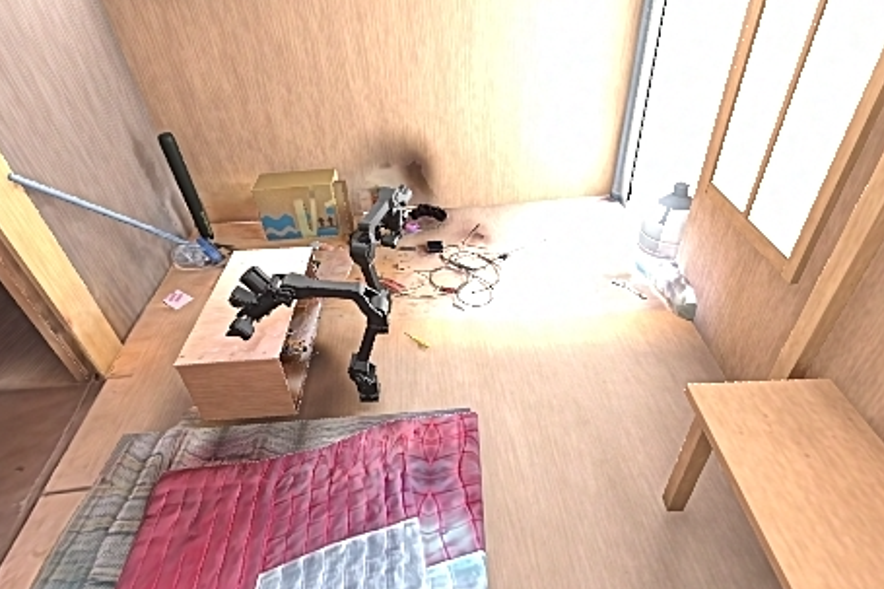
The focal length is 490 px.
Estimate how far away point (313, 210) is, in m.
2.447
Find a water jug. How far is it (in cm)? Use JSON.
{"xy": [667, 216], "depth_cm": 196.6}
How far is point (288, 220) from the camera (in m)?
2.466
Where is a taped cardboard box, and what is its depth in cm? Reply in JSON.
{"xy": [309, 201], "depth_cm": 241.4}
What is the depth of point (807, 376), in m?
1.276
